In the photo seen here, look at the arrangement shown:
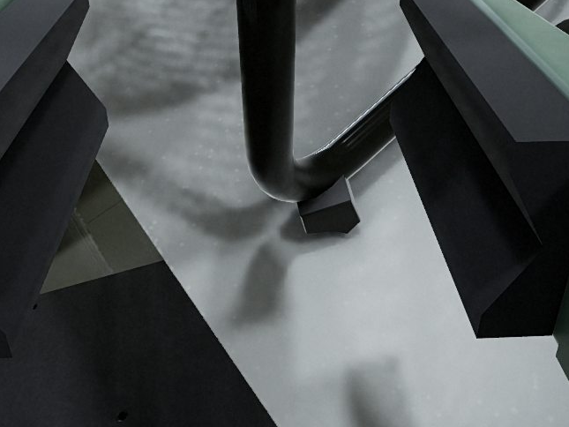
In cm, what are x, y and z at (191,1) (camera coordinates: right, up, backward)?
(-3.7, 8.5, -26.8)

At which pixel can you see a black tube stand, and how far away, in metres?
(269,123), 0.143 metres

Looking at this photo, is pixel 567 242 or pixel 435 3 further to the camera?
pixel 435 3

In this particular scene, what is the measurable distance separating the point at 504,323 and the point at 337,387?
0.104 meters

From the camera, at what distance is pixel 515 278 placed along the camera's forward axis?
0.198 feet

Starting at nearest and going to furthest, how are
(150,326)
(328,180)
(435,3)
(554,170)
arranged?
(554,170)
(435,3)
(328,180)
(150,326)

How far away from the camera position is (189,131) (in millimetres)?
226

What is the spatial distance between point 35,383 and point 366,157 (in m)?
0.642

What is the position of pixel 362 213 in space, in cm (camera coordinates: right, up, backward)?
(2.2, 0.0, -18.9)

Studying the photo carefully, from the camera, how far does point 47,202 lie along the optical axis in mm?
77

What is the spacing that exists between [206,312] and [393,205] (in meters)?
0.060

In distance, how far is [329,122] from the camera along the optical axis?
21.2 cm

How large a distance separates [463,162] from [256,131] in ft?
0.244

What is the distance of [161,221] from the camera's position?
8.14 inches

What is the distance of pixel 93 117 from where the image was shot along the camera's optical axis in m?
0.097

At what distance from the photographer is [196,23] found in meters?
0.259

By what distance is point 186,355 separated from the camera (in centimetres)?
69.3
